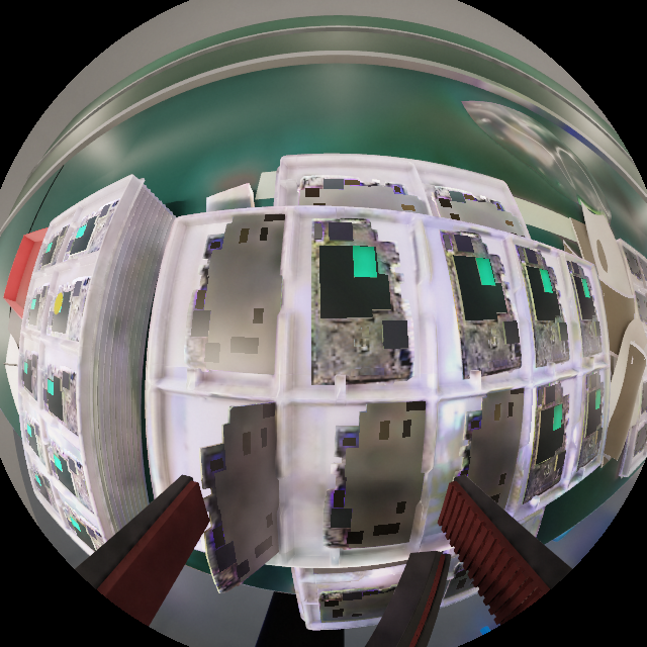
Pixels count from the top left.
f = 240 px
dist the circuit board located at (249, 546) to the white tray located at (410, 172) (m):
0.269
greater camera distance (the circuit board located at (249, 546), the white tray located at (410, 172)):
white tray
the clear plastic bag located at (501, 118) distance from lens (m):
0.225
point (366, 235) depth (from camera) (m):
0.135
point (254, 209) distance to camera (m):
0.133
